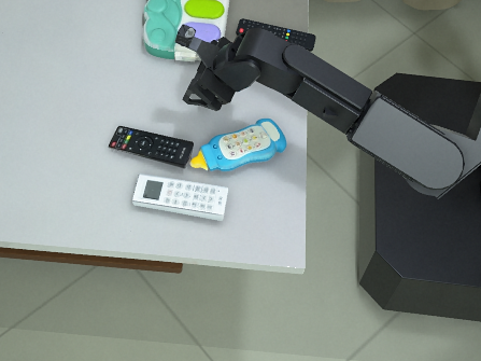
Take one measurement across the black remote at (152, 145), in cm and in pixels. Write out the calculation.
True span ~ 14.8 cm
Opposite edges: (113, 134), (191, 156)
Span in the image = sqrt((191 - 113)**2 + (156 - 134)**2) = 81 px
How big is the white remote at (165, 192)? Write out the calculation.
True span ~ 15.4 cm
Opposite edges: (134, 187), (225, 204)
Span in the image = sqrt((225 - 134)**2 + (204 - 187)**2) = 93 px
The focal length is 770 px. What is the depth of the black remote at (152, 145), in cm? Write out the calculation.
Depth = focal length * true span / span in the image = 770 * 14.8 / 81 = 140.7 cm
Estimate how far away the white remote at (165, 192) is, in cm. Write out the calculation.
Depth = focal length * true span / span in the image = 770 * 15.4 / 93 = 127.5 cm
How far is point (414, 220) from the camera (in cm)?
186.9
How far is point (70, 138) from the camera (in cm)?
134.8
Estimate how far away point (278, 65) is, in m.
1.17
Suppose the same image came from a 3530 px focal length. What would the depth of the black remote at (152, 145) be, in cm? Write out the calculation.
Depth = focal length * true span / span in the image = 3530 * 14.8 / 81 = 645.0 cm
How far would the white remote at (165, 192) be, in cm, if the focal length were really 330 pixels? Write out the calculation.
Depth = focal length * true span / span in the image = 330 * 15.4 / 93 = 54.6 cm
